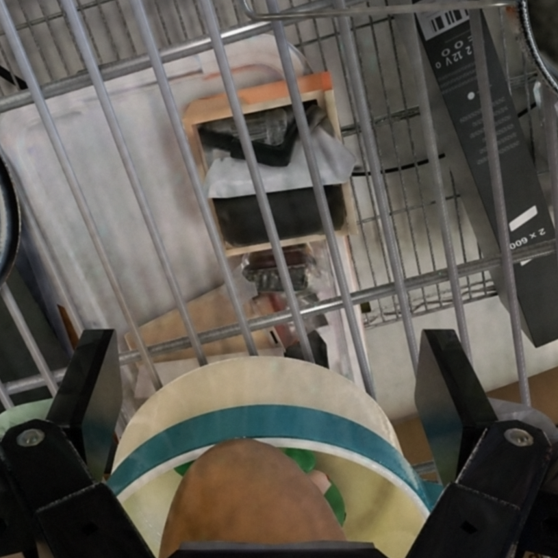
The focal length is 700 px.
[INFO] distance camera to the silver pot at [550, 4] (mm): 220
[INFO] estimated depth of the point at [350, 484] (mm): 299
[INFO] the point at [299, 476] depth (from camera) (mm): 201
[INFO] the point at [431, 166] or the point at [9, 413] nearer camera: point at [9, 413]
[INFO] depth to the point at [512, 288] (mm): 265
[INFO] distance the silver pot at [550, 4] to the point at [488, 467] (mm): 162
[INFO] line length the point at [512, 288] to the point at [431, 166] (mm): 59
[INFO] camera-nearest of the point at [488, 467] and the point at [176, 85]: point at [488, 467]
